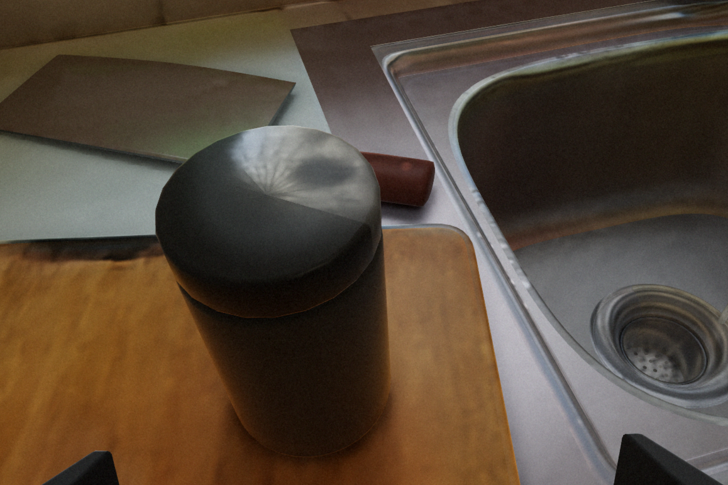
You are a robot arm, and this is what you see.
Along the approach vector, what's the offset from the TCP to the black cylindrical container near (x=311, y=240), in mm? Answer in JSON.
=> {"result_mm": 55}
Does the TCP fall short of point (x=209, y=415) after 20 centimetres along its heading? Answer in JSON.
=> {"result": false}
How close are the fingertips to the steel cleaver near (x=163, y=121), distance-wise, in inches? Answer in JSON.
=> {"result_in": 13.2}
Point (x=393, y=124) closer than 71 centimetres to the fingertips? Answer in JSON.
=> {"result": true}
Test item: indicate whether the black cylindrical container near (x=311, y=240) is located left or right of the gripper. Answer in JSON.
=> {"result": "left"}
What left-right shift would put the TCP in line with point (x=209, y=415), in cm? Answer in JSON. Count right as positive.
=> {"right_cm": -5.8}
